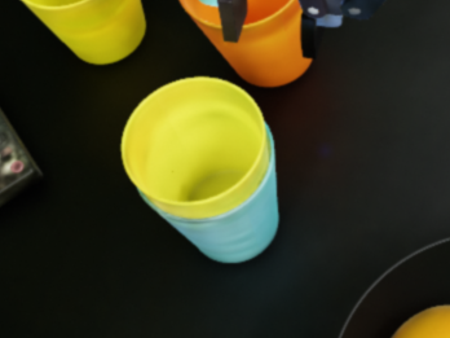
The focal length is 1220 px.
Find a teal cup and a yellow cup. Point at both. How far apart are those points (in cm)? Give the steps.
Teal cup: pixel (257, 231), depth ≈ 68.4 cm
Yellow cup: pixel (170, 148), depth ≈ 69.8 cm
Gap across the image ≈ 6.7 cm
Depth gap = 69.8 - 68.4 = 1.4 cm
Total distance = √(gap across the image² + depth gap²) = √(6.7² + 1.4²) = 6.8 cm
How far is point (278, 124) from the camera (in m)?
0.762
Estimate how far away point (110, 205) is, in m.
0.757
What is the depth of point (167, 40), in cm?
81.8
